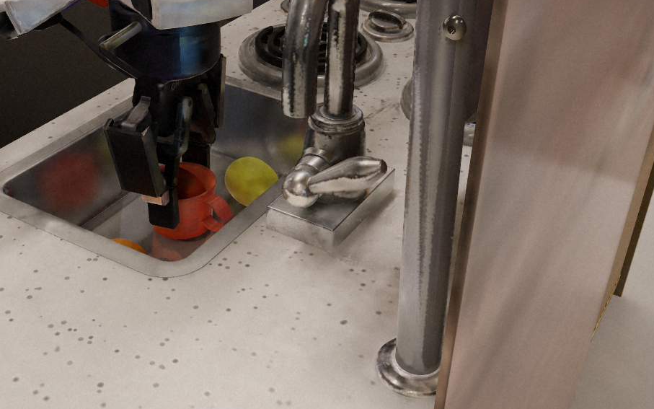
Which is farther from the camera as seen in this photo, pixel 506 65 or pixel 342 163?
pixel 342 163

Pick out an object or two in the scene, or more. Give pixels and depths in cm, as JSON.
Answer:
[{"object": "stove knob", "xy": [381, 18], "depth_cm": 84.6}, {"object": "tap lever", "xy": [318, 174], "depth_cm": 52.2}]

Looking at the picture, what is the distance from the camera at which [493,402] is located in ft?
1.861

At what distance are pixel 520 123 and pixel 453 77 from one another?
4.2 centimetres

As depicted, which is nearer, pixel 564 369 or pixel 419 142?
pixel 419 142

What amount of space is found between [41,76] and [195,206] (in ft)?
4.796

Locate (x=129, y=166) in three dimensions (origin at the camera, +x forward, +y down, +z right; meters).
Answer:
(0.586, -0.026, -0.136)

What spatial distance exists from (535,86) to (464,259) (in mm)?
84

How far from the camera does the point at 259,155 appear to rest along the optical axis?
754 mm

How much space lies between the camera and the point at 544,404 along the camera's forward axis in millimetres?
863

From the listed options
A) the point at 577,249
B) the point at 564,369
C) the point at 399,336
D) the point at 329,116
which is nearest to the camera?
the point at 399,336

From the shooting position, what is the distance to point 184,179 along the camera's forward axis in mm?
650

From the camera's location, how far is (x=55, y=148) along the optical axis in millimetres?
641

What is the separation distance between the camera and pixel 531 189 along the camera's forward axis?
0.451 m

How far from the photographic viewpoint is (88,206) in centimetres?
68.0

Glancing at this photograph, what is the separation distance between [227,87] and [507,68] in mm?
441

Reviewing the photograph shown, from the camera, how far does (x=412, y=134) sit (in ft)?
1.265

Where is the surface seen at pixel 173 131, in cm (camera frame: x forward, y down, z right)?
(61.6, -5.3, -11.1)
